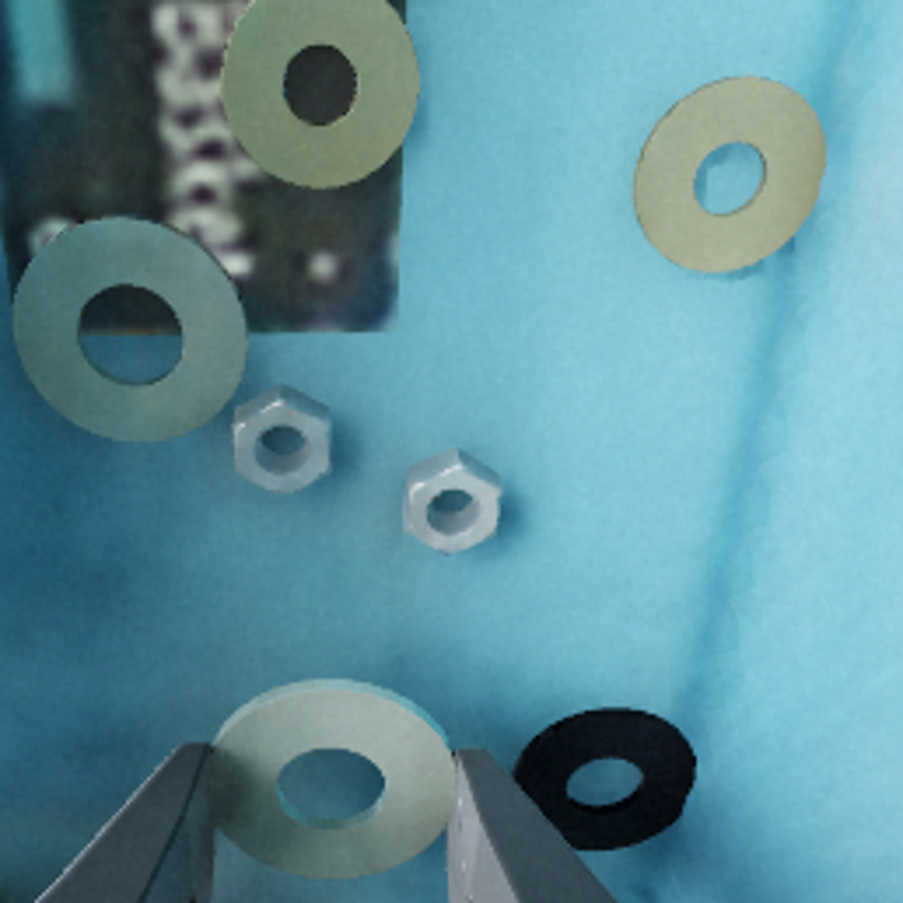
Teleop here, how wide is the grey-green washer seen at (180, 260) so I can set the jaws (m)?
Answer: 0.023 m.
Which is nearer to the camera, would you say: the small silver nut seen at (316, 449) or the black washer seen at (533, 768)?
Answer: The small silver nut.
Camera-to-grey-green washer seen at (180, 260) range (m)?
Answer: 0.100 m.
